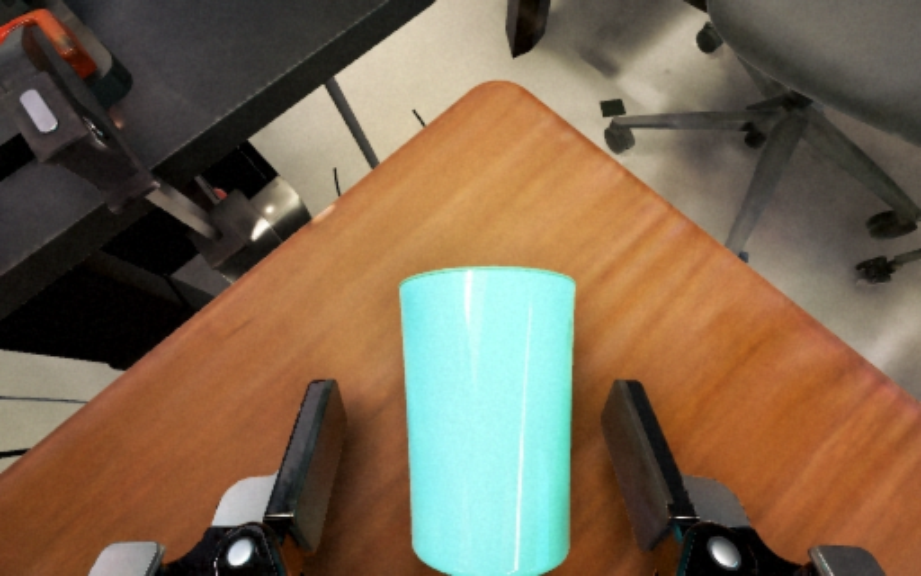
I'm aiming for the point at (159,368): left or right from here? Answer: Confirmed: left.
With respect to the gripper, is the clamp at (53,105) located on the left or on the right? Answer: I'd say left.
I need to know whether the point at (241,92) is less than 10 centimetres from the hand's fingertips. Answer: No.
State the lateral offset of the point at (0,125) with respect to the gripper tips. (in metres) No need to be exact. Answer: It's 0.19 metres to the left.
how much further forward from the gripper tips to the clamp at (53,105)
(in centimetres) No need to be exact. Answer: 5 centimetres ahead.
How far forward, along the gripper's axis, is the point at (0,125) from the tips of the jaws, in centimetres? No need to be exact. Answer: It's 9 centimetres.
